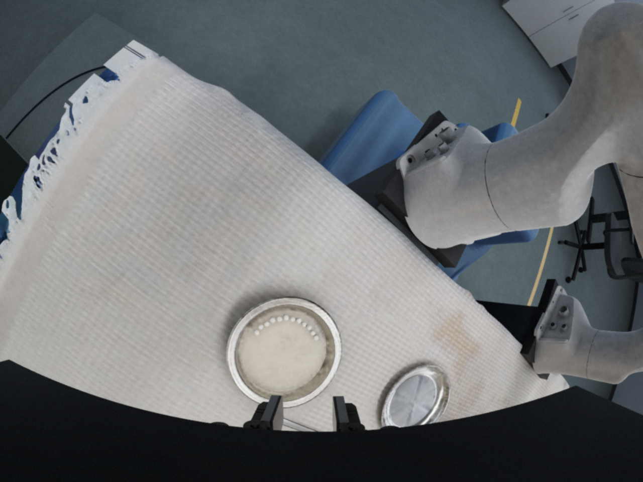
Input: Verify: the silver bowl @ <258, 358> has smaller depth from the camera than the surface at <611, 131>.
a) Yes
b) No
Output: b) No
Input: What's the depth to the surface at <406, 167>?
a) 0.692 meters
b) 0.233 meters
c) 0.135 meters
d) 0.401 meters
Output: d) 0.401 meters
Input: How far into the scene is the surface at <533, 152>, counting from the camera?
a) 0.132 meters
b) 0.219 meters
c) 0.080 meters
d) 0.362 meters
Output: b) 0.219 meters
